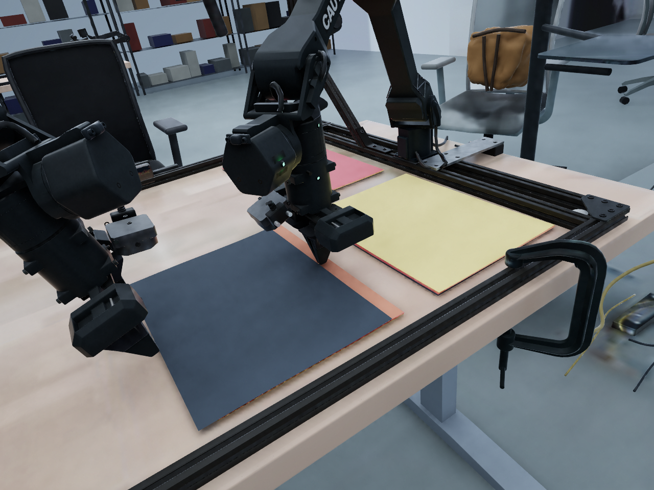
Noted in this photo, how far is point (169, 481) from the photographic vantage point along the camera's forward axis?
0.343 meters

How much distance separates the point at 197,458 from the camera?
0.361 meters

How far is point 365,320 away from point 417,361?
0.079 meters

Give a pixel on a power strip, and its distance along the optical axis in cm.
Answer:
[636,321], 150.9 cm

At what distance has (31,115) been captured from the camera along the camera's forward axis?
1.926m

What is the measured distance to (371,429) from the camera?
1.296 m

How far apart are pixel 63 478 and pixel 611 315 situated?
68.59 inches

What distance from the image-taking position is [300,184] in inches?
20.45

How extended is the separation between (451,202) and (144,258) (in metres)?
0.503

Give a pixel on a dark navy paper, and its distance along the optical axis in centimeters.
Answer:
[237,291], 57.9 centimeters

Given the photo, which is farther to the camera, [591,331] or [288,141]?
[591,331]

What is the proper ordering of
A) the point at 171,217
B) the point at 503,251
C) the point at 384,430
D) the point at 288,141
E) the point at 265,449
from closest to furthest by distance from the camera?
1. the point at 265,449
2. the point at 288,141
3. the point at 503,251
4. the point at 171,217
5. the point at 384,430

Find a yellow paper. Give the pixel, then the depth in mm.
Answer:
(422, 236), 641 mm

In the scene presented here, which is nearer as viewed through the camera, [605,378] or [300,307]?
[300,307]

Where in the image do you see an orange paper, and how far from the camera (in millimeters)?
(357, 286), 557 millimeters

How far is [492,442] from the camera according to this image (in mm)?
1173

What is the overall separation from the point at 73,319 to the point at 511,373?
53.46 inches

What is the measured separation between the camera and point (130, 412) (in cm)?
43.3

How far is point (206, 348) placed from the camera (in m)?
0.491

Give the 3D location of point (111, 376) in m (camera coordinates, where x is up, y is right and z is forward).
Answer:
(-0.143, -0.234, 0.479)

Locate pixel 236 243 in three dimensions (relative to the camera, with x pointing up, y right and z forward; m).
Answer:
(0.002, -0.142, 0.692)
